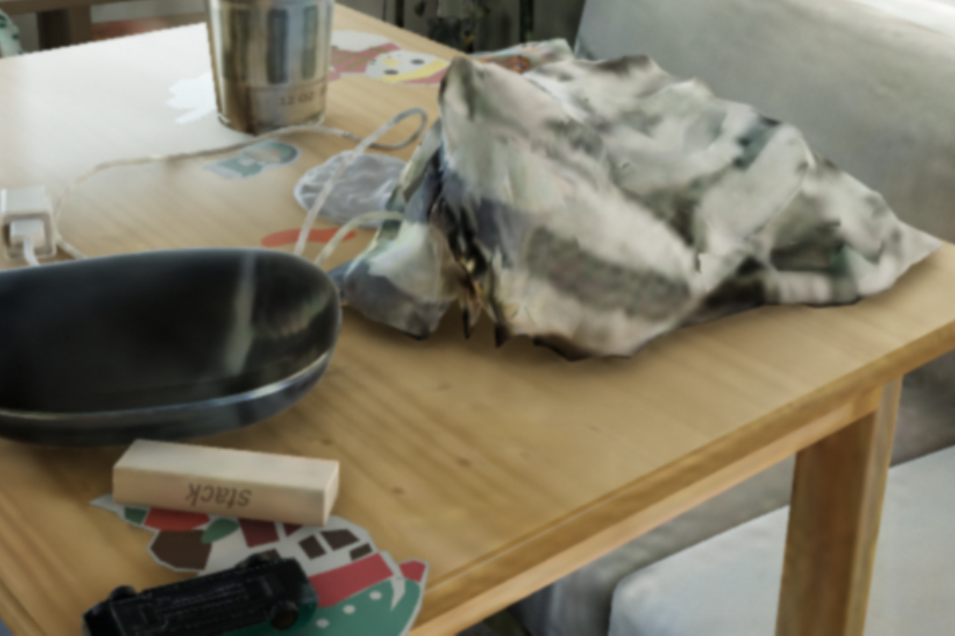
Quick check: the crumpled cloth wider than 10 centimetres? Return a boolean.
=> True
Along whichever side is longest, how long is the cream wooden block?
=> About 7.8 centimetres
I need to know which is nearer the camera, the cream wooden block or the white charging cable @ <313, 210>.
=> The cream wooden block
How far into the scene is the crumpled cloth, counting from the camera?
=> About 58.3 centimetres
